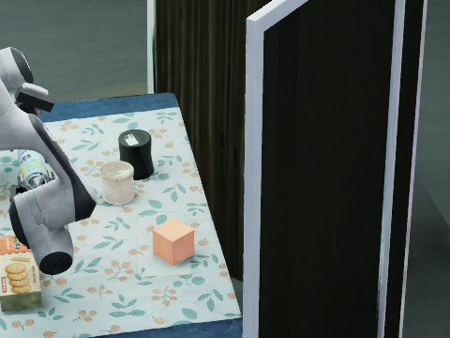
> Does a 0.1 feet opening suffice to grasp the orange cube block across its width? Reply YES or NO.
NO
> Distance, the orange cube block located at (172,238) to the round container located at (118,195) (feet)? Leave out the unit.
0.9
